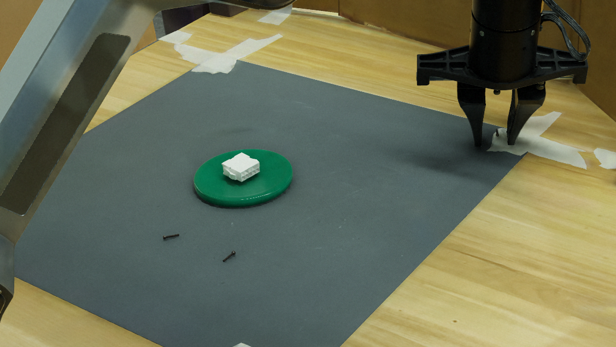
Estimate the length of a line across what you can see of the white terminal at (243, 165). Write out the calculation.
True span ≈ 3.1 cm
Edges: (226, 175), (256, 159)
Span in the image = √((256 − 226)² + (175 − 159)²) = 34 px
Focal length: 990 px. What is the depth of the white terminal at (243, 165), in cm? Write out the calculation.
Distance from the camera = focal length × true span / span in the image = 990 × 3.1 / 34 = 90.3 cm
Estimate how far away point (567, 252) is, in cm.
77.2
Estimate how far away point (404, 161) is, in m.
0.896
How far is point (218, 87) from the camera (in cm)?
104.0
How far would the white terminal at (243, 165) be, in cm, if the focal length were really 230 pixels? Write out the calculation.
Distance from the camera = focal length × true span / span in the image = 230 × 3.1 / 34 = 21.0 cm
